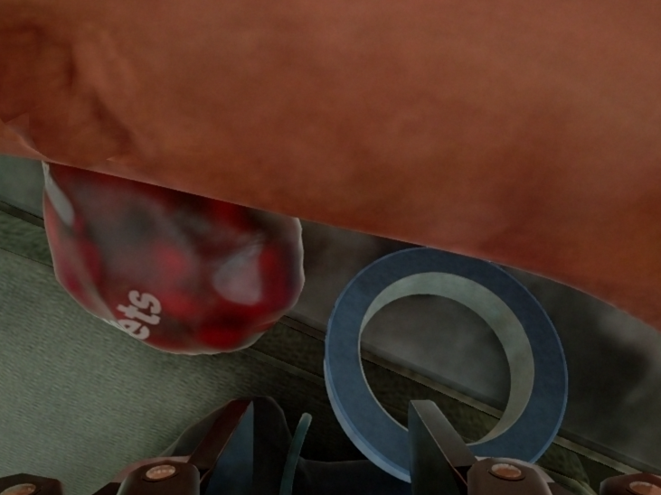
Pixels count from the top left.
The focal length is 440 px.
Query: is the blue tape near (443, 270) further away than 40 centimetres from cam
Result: No.
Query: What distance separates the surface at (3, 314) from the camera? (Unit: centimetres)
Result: 25.4 centimetres.
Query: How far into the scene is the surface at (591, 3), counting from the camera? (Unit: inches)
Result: 2.9 inches.
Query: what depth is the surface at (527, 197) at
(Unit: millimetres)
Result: 100 millimetres.
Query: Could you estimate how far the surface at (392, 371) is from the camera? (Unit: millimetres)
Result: 275 millimetres.
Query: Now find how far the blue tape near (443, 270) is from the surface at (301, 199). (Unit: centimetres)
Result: 12.5 centimetres.
